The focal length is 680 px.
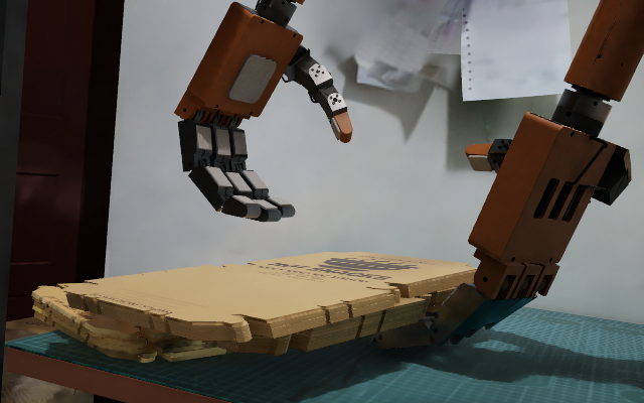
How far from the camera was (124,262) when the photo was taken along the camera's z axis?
1.266 m

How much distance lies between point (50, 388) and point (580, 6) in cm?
86.5

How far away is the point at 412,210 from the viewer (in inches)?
41.53

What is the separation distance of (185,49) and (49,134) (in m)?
0.307

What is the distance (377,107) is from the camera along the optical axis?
1.076 metres

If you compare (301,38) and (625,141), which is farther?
(625,141)

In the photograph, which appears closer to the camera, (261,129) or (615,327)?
(615,327)

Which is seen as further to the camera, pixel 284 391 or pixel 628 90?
pixel 628 90

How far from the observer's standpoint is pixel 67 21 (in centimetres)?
127.5

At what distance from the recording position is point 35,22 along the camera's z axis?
1237mm

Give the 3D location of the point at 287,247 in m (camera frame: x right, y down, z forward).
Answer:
(-0.058, 0.077, 1.138)

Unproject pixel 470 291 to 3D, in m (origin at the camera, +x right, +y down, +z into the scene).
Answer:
(0.129, 0.079, 0.592)

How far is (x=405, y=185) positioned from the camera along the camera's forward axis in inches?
41.69

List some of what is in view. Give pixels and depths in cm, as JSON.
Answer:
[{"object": "flat tan cardboard box", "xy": [216, 290], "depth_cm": 55.4}]

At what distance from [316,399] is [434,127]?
624 mm

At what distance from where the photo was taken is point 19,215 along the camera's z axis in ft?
4.093

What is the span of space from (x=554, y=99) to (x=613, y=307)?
0.304 m

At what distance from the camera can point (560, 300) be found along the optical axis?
0.971 meters
